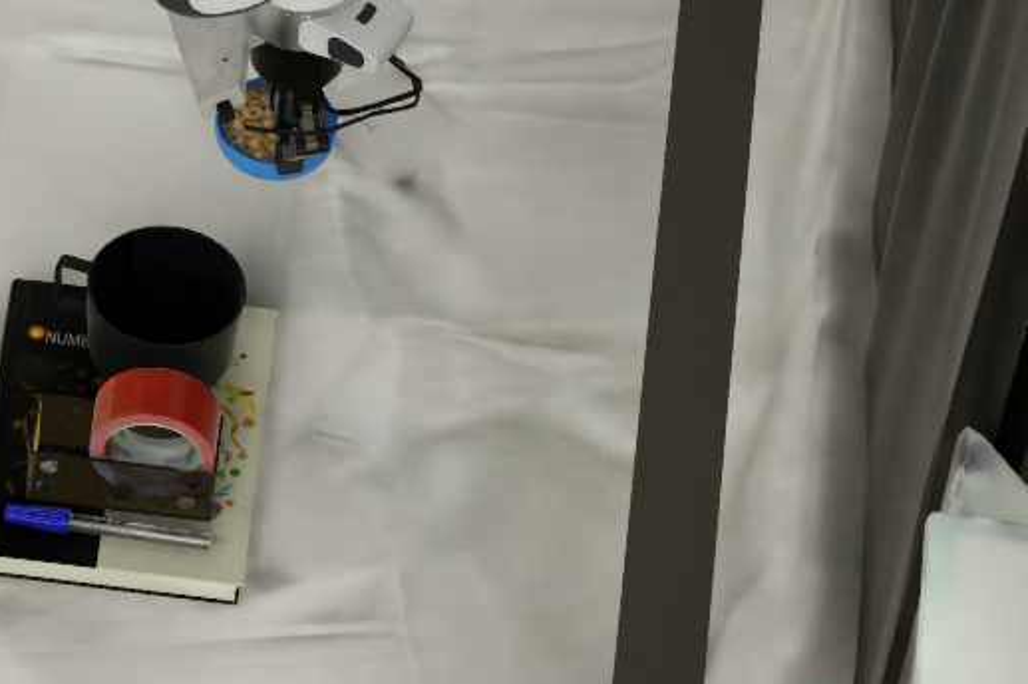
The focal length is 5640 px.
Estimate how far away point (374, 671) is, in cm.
435.5
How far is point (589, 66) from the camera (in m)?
4.772
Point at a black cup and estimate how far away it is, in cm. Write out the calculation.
Location: (144, 283)
Edge pixels: (53, 295), (242, 310)
Size in pixels = √((242 - 53)² + (310 - 295)²) = 190 px
True size ≈ 15.1 cm
Distance = focal length × true size / size in pixels = 5640 × 15.1 / 190 = 448.2 cm
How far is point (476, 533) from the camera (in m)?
4.447
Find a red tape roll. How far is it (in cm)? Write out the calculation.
Location: (173, 400)
Edge pixels: (95, 408), (218, 424)
Size in pixels = √((218 - 95)² + (424 - 408)²) = 124 px
True size ≈ 9.5 cm
Distance = focal length × true size / size in pixels = 5640 × 9.5 / 124 = 432.1 cm
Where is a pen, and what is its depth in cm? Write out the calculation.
Location: (58, 515)
Edge pixels: (6, 511), (210, 545)
Size in pixels = √((210 - 6)² + (545 - 511)²) = 207 px
True size ≈ 16.0 cm
Distance = focal length × true size / size in pixels = 5640 × 16.0 / 207 = 435.9 cm
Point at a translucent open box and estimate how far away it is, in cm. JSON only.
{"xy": [140, 486], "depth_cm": 437.3}
